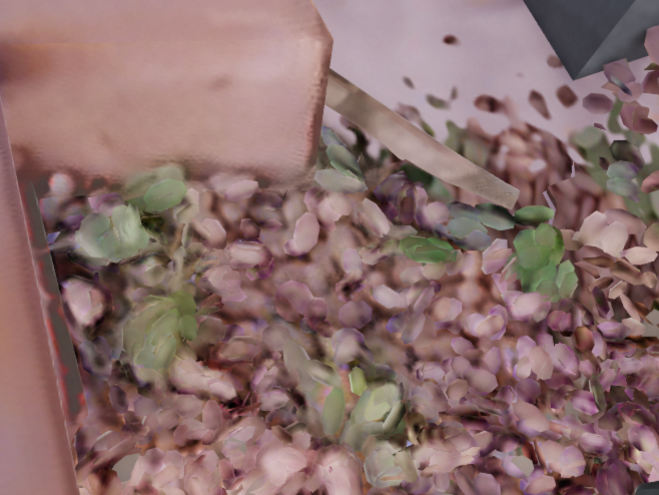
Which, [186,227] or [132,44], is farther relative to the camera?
[186,227]

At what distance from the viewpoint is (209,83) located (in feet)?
1.368

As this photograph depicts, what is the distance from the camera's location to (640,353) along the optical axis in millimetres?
485

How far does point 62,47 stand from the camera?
1.258 feet

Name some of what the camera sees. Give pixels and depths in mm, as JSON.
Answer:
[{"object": "long thin curved strip", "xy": [363, 104], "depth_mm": 508}]

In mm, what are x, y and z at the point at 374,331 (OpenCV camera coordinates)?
(25, 47, 461)

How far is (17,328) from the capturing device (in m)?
0.263

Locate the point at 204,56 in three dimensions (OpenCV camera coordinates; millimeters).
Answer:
(-61, -93, 403)

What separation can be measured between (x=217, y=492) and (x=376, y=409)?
88 mm

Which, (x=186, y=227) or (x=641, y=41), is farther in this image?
(x=641, y=41)

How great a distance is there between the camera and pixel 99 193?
0.464 meters

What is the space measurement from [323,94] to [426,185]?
0.103 metres

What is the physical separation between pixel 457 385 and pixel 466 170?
0.146m

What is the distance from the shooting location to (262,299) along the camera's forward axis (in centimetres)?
46.4

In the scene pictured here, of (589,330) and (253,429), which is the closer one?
(253,429)

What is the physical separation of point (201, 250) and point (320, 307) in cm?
7.4

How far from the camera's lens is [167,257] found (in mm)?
442

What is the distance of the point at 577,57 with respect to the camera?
567 millimetres
